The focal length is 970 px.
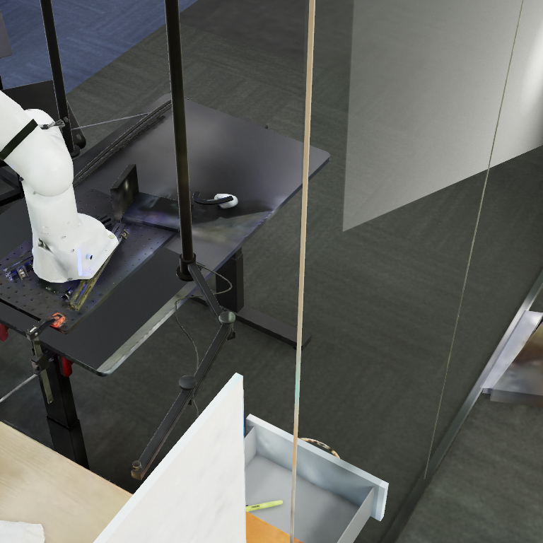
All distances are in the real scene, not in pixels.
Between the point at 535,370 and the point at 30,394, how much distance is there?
5.275ft

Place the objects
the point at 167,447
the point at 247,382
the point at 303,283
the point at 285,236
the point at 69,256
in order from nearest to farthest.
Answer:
the point at 303,283, the point at 69,256, the point at 167,447, the point at 247,382, the point at 285,236

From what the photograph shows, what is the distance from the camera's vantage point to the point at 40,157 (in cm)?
204.9

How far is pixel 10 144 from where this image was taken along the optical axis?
203.5cm

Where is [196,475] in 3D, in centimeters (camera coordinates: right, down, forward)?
(-11.4, 31.2, 148.0)

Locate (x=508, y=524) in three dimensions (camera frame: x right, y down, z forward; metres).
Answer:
(0.671, 0.715, 2.738)

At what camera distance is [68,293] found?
91.07 inches

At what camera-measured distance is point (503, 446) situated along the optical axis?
2937 millimetres

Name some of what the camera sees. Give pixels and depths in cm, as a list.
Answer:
- black l-shaped stand (133,205): 257.3 cm

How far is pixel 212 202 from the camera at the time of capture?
255.5 cm

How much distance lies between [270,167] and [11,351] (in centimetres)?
112.4

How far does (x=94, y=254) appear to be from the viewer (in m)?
2.374

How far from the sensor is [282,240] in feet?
11.903

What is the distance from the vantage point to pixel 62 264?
2300 millimetres

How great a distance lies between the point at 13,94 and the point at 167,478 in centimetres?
246.7

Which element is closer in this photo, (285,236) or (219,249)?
(219,249)

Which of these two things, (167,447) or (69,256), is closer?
(69,256)

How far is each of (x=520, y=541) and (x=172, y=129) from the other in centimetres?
155.0
